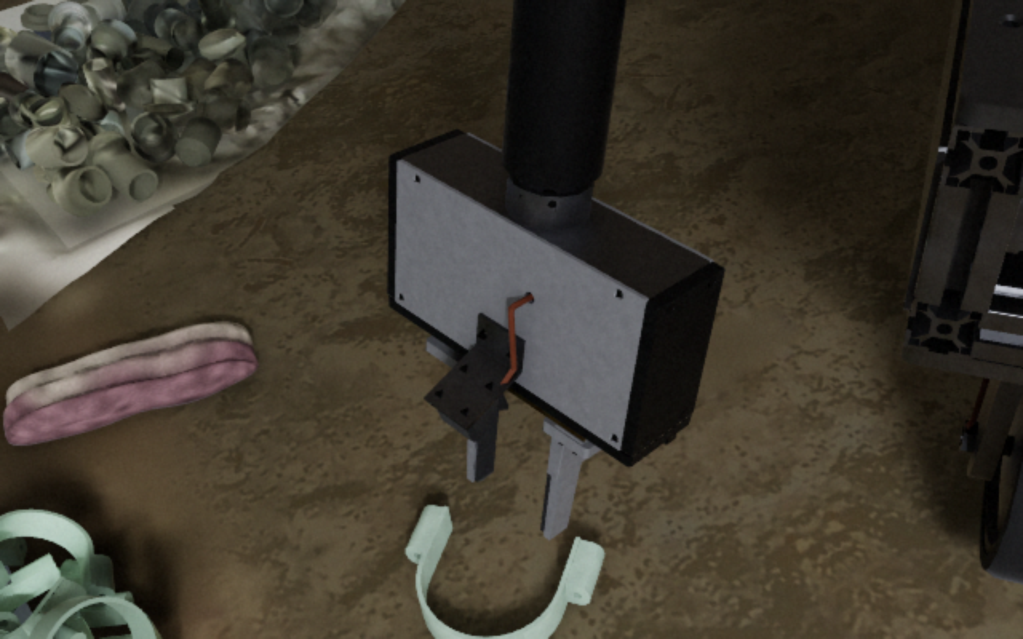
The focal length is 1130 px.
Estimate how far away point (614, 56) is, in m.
0.42
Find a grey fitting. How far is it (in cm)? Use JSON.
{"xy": [208, 48], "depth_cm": 113.7}
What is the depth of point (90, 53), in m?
1.14
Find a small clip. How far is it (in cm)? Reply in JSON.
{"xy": [91, 566], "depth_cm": 71.0}
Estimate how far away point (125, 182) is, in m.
1.02
